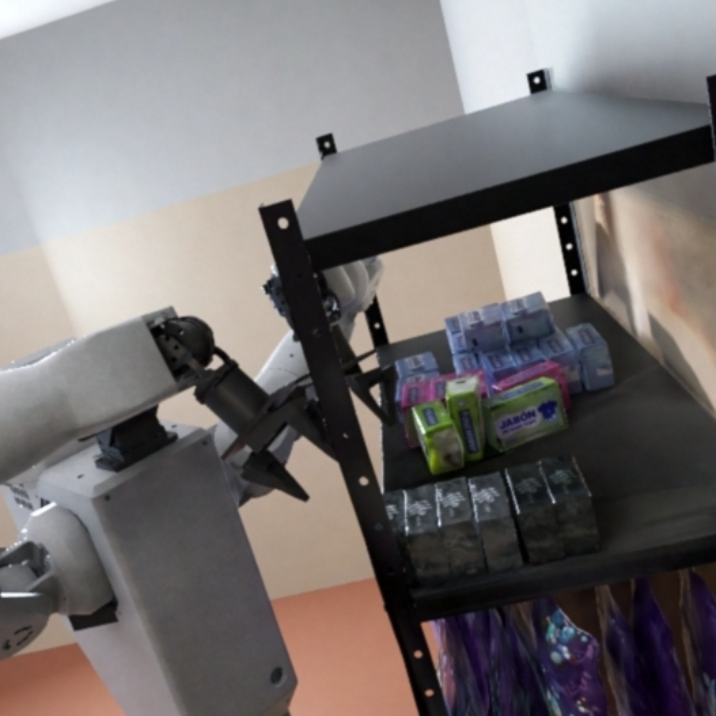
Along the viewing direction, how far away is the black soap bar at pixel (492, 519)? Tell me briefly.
Looks like 864 millimetres.
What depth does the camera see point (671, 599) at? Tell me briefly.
About 1123 millimetres from the camera.
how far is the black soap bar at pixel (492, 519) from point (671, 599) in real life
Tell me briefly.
Close to 403 millimetres.
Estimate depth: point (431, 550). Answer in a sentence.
I'd say 881 millimetres.
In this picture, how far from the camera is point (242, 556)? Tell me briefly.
Roughly 1169 millimetres.
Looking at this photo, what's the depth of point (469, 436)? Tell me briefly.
Maybe 1131 millimetres.
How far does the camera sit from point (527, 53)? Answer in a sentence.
Its depth is about 1739 millimetres.
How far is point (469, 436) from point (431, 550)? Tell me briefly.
Around 276 millimetres, point to point.
